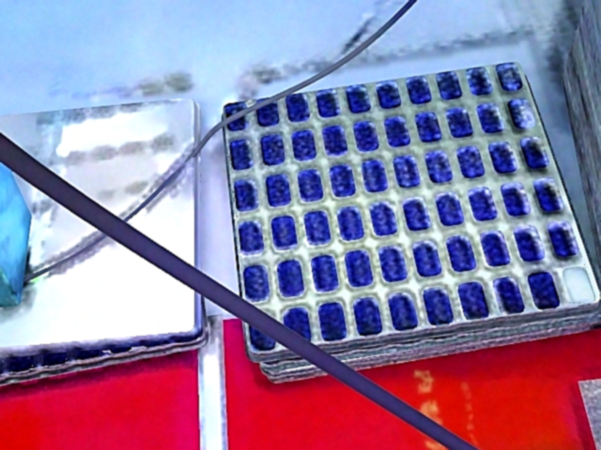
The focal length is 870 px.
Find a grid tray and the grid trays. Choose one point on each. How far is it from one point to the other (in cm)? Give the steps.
Grid tray: at (397, 208), depth ~ 70.2 cm
Grid trays: at (478, 336), depth ~ 66.5 cm
Offset across the image ~ 11.3 cm
Depth offset = 70.2 - 66.5 = 3.7 cm
Total distance = sqrt(offset across the image**2 + depth offset**2) = sqrt(11.3**2 + 3.7**2) = 11.9 cm
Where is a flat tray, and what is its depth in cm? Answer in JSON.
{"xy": [69, 361], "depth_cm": 69.4}
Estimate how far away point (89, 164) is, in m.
0.778
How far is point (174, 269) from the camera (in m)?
0.305
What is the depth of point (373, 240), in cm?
68.8
